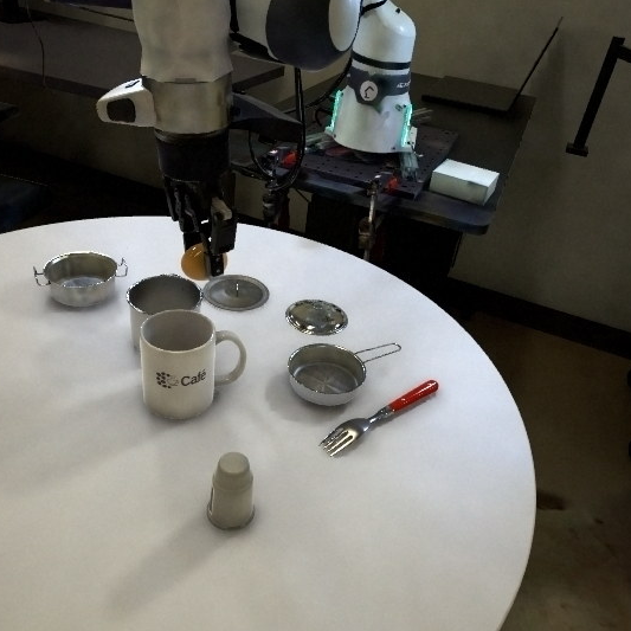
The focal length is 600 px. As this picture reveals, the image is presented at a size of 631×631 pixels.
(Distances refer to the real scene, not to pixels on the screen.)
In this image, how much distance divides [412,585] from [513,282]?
188.5 centimetres

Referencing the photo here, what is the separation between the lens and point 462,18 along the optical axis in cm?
191.4

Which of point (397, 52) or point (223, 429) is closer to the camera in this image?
point (223, 429)

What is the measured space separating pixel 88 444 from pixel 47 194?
49.18 inches

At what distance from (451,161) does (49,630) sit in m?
1.006

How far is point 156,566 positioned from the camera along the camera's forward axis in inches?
20.73

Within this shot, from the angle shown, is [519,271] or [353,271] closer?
[353,271]

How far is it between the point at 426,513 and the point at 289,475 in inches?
5.77

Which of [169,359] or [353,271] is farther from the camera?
[353,271]

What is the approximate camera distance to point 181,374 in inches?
25.17

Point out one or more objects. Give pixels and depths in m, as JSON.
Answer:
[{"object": "grey container", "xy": [227, 481], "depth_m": 0.536}, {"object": "white box", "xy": [457, 184], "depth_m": 1.096}, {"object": "red handled fork", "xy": [354, 427], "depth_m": 0.682}, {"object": "open silver pot", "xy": [78, 271], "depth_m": 0.892}, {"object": "white mug", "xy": [186, 348], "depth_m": 0.715}, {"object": "silver pan", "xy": [323, 386], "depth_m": 0.753}]

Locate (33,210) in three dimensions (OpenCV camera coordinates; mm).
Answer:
(-769, -287, 1619)

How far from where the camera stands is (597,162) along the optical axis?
1960 millimetres

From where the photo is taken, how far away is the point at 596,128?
6.279ft

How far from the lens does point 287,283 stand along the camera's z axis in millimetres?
951

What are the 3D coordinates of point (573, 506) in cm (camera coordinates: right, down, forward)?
(69.1, 51.0, 160.4)

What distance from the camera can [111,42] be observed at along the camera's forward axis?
2.200 metres

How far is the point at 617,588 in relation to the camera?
141.1 cm
